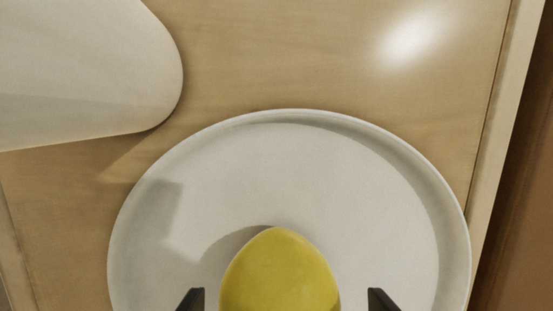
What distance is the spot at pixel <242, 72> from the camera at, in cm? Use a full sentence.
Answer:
The spot at pixel <242, 72> lies at roughly 11.4 cm from the camera.
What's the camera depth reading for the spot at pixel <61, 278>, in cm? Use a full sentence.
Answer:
The spot at pixel <61, 278> has a depth from the camera of 14.2 cm.
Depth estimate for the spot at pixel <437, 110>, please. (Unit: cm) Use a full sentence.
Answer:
The spot at pixel <437, 110> appears at a camera distance of 12.0 cm.
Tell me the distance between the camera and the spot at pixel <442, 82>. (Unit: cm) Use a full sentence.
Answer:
The photo places the spot at pixel <442, 82> at a depth of 11.7 cm.
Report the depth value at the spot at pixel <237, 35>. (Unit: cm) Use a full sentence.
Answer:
Along the camera's viewing axis, the spot at pixel <237, 35> is 11.0 cm out.
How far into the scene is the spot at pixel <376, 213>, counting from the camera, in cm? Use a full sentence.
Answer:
From the viewpoint of this photo, the spot at pixel <376, 213> is 12.9 cm away.
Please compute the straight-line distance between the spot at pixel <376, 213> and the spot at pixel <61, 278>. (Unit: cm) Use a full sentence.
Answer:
Between the spot at pixel <376, 213> and the spot at pixel <61, 278>, the distance is 26.6 cm.
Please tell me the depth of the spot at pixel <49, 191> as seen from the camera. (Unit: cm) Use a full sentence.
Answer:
The distance between the lens and the spot at pixel <49, 191> is 12.8 cm.
